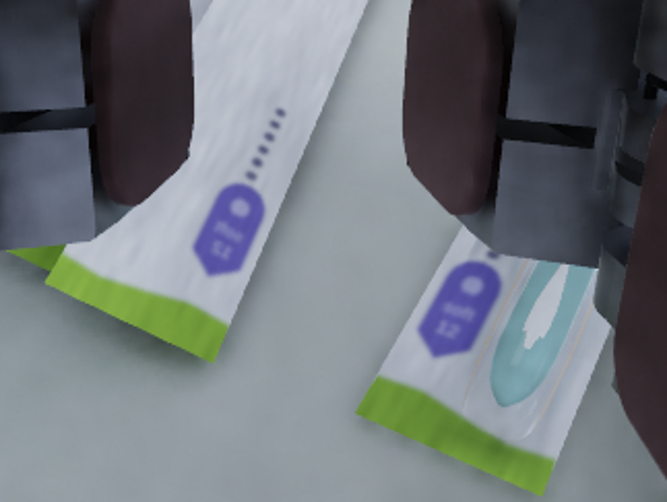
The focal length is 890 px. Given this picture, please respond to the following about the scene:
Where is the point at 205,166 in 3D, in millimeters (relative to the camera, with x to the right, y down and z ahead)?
(-36, -24, 250)

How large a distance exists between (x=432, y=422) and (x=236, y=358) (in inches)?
2.01

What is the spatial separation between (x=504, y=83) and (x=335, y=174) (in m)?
0.159

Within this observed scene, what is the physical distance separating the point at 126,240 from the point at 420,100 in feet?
0.390

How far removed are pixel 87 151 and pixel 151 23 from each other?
0.84 inches

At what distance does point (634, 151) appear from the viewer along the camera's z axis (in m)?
0.095

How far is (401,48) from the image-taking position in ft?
0.999

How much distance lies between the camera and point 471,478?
0.669 feet

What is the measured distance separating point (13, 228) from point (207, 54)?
0.560 feet

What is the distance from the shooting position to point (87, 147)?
0.110 metres

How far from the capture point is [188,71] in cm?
13.6

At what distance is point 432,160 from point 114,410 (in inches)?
4.76

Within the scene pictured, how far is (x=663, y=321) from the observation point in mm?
72

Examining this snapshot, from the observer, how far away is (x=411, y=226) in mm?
253

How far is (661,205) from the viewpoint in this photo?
0.237 ft

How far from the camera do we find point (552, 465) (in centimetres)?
20.5

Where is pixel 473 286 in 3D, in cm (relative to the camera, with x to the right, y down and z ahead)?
(3.7, 0.9, 23.7)

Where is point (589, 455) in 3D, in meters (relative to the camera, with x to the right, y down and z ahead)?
(0.059, 0.047, 0.208)
